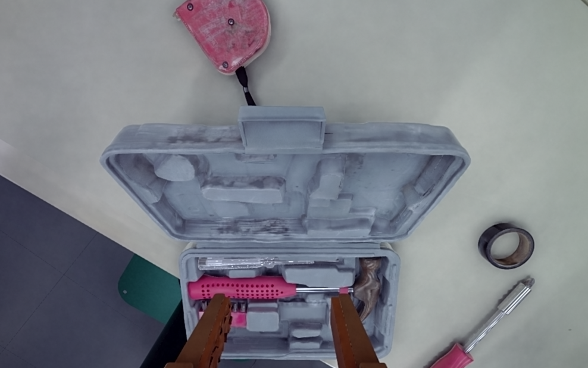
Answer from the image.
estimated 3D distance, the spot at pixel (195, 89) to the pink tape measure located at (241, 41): 0.058 m.
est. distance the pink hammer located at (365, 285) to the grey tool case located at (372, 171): 0.122 m.
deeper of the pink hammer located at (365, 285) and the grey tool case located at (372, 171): The pink hammer.
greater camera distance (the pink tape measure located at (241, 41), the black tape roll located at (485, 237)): The black tape roll.
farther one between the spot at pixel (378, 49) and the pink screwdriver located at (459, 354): The pink screwdriver located at (459, 354).
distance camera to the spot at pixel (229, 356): 0.268 m.
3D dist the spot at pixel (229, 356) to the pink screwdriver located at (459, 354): 0.229 m.
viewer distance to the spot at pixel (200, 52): 0.224 m.
